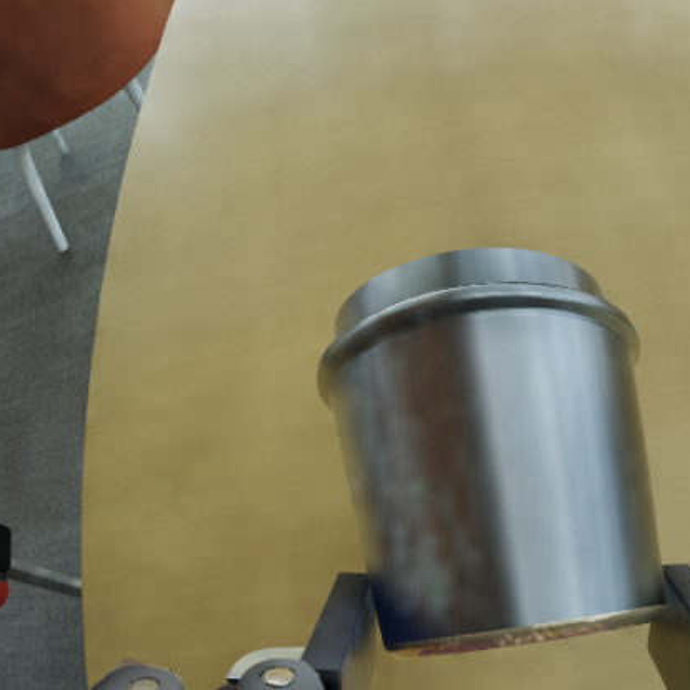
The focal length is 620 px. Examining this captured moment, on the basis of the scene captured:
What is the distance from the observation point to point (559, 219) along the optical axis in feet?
0.84

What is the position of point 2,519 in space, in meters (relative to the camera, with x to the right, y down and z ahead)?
(-0.719, 0.326, 1.124)

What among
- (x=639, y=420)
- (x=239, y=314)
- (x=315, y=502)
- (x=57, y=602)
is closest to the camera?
(x=639, y=420)

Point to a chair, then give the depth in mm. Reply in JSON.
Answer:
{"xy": [59, 57], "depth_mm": 985}

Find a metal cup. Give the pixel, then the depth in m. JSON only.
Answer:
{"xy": [520, 427], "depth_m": 0.100}

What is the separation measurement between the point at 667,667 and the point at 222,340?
212 mm

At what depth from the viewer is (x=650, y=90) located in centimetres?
28.9

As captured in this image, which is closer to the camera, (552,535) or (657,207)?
(552,535)

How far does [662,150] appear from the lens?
0.27 meters

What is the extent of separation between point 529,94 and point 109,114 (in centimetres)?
173.9

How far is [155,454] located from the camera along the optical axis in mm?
244

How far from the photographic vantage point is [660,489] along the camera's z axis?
7.49 inches

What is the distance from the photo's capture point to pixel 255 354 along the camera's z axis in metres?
0.26

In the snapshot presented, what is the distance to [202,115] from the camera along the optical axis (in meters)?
0.35

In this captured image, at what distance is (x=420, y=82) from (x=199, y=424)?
0.21 m

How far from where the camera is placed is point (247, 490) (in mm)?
226

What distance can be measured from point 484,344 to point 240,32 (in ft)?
1.23

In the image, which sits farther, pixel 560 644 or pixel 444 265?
pixel 560 644

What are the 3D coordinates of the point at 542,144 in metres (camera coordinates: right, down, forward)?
(0.092, -0.099, 0.281)
